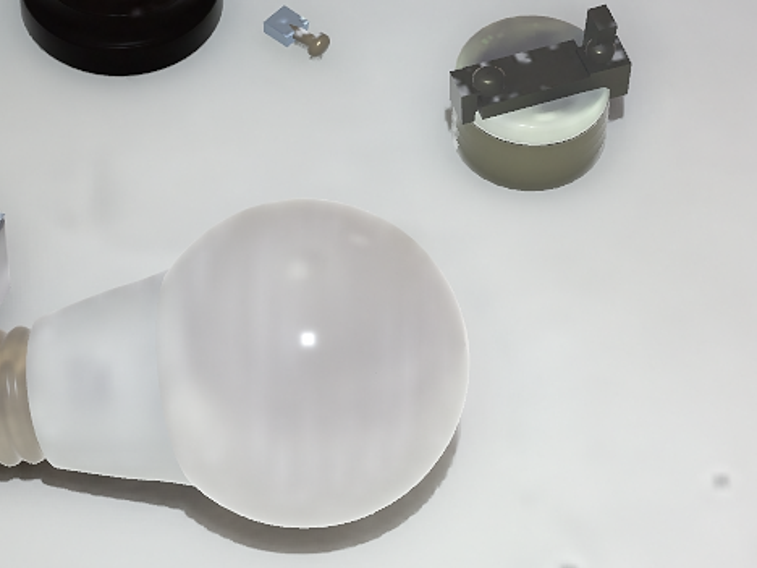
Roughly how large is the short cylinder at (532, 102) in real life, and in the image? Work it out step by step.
Real size ~ 3.5 cm
Opposite edges: (453, 114), (627, 89)
Apparent size = sqrt((627 - 453)**2 + (114 - 89)**2) = 176 px
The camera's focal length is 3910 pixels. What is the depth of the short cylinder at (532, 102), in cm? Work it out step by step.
Distance from the camera = focal length * real size / apparent size = 3910 * 3.5 / 176 = 77.8 cm
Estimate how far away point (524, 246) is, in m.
0.780
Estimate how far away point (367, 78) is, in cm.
80.7
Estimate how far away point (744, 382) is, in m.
0.759
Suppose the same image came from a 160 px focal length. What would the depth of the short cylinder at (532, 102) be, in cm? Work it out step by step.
Distance from the camera = focal length * real size / apparent size = 160 * 3.5 / 176 = 3.2 cm
